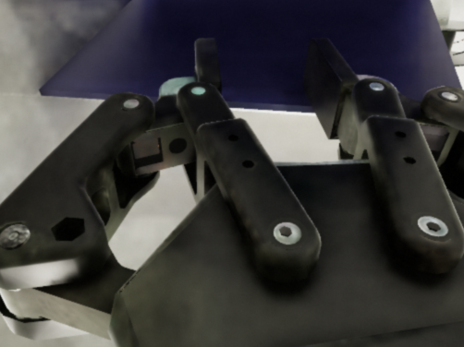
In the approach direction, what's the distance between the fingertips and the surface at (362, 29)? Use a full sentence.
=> The along-axis distance from the fingertips to the surface at (362, 29) works out to 4.5 centimeters.
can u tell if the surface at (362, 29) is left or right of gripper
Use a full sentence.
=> The side of the gripper that the surface at (362, 29) is on is the right.
